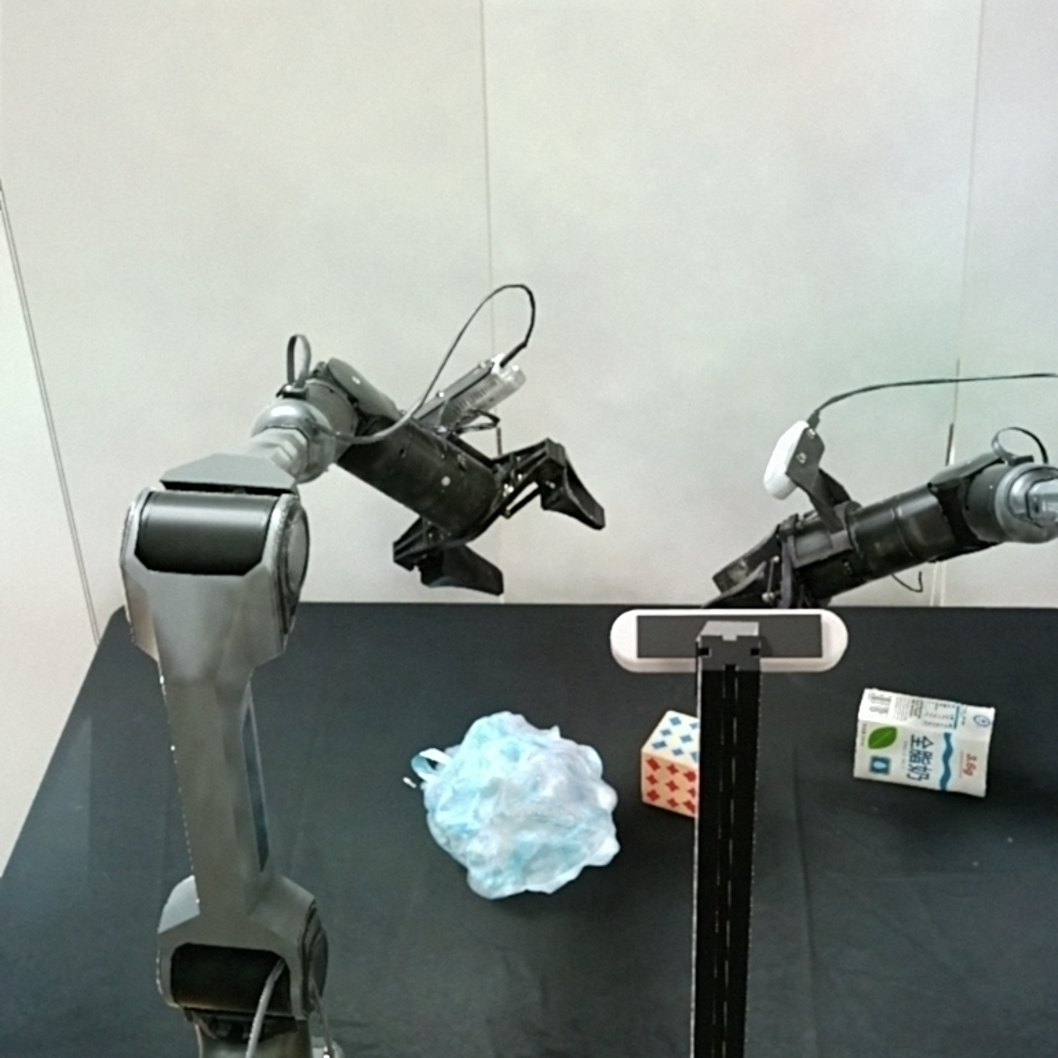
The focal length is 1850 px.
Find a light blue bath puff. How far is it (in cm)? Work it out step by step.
Position in the image: (514, 835)
Opposite edges: (476, 721), (562, 884)
Apparent span = √((562 - 476)² + (884 - 721)²) = 184 px
Real span ≈ 14.3 cm
Distance from the camera = focal length · real span / apparent span = 1850 · 14.3 / 184 = 143.8 cm
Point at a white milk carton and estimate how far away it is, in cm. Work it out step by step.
Position in the image: (889, 745)
Opposite edges: (858, 731), (987, 752)
Apparent span = √((987 - 858)² + (752 - 731)²) = 131 px
Real span ≈ 10.5 cm
Distance from the camera = focal length · real span / apparent span = 1850 · 10.5 / 131 = 148.3 cm
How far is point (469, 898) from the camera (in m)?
1.45
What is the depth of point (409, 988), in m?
1.38
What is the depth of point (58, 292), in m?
1.64
